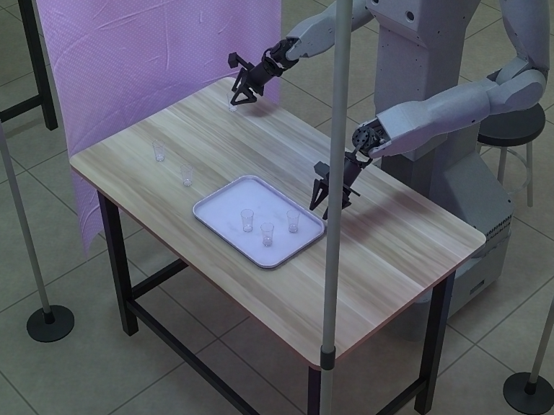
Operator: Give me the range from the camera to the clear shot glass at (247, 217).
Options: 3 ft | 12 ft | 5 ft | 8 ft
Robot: 8 ft
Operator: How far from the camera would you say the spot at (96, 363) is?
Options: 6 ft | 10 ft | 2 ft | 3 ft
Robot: 10 ft
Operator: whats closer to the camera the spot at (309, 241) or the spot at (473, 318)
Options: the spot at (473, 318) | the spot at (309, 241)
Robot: the spot at (309, 241)
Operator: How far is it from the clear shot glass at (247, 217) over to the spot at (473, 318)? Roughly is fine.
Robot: 4 ft
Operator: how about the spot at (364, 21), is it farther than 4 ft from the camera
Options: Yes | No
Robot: Yes
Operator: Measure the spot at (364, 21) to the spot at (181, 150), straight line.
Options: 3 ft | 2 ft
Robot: 2 ft
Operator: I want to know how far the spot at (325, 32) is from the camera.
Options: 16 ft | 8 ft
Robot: 8 ft
